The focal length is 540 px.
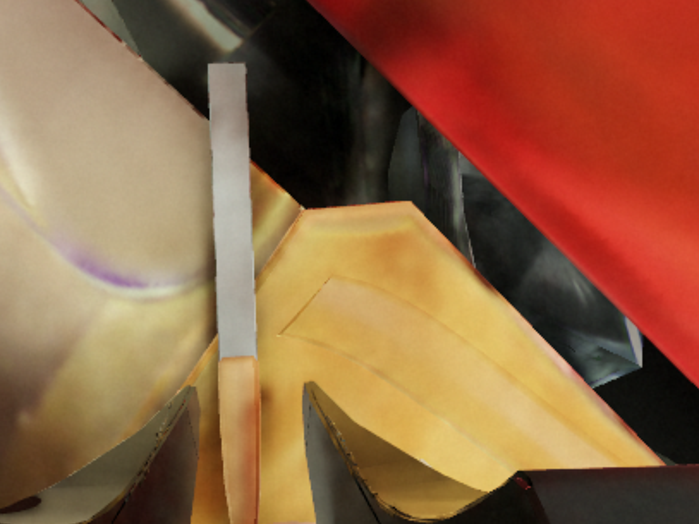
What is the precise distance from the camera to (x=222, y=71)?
15.8 centimetres

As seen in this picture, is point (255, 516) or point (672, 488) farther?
point (255, 516)

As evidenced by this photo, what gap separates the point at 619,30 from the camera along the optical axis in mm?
97

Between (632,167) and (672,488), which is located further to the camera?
(632,167)

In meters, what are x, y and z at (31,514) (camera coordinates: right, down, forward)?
(-0.039, 0.031, 0.060)

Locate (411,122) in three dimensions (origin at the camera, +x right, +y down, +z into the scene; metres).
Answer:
(0.072, -0.184, 0.735)

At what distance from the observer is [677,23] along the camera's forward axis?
0.291ft

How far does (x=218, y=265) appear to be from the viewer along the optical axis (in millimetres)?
157

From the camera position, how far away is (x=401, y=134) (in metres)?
0.793

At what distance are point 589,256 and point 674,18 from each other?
107 mm

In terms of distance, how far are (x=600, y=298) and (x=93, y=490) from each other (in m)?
0.816

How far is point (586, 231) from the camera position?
0.563ft

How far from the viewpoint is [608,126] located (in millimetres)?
121

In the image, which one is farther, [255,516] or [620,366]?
[620,366]

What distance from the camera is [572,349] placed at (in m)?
0.831

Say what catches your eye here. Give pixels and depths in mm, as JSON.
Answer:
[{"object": "silver file", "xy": [246, 368], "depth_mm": 155}]

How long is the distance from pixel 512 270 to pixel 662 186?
0.827m

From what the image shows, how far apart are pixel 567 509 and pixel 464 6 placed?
110 millimetres
